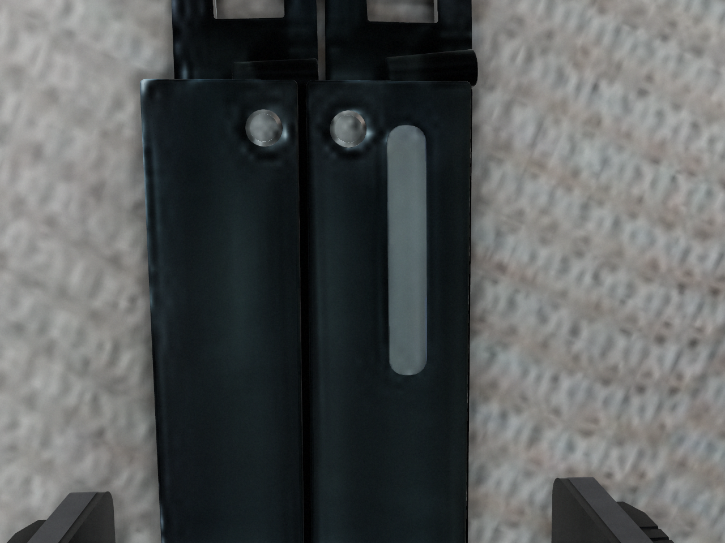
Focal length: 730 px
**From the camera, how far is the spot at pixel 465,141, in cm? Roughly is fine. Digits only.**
14

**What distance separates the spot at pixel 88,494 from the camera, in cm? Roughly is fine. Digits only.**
13

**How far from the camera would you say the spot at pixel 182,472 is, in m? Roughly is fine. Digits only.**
0.14

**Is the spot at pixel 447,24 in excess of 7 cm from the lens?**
Yes.

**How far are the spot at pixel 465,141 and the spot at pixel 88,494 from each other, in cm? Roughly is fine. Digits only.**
10

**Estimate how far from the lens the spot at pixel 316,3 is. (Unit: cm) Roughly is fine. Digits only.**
14

